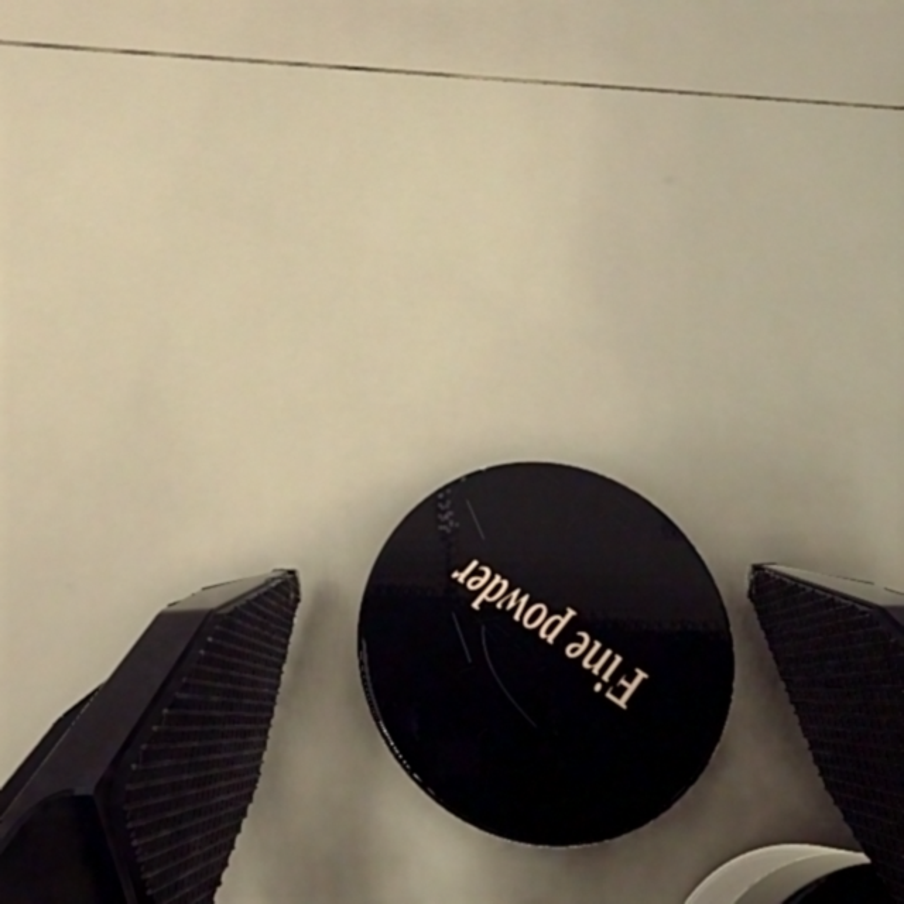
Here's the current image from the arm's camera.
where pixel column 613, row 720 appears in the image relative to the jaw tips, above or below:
below
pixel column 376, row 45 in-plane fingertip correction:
left by 1.5 inches, up by 4.1 inches
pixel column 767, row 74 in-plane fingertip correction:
right by 3.2 inches, up by 3.7 inches
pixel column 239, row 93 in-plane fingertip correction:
left by 3.0 inches, up by 3.5 inches
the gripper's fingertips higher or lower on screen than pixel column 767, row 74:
lower
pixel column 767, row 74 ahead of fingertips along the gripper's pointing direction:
5.2 inches
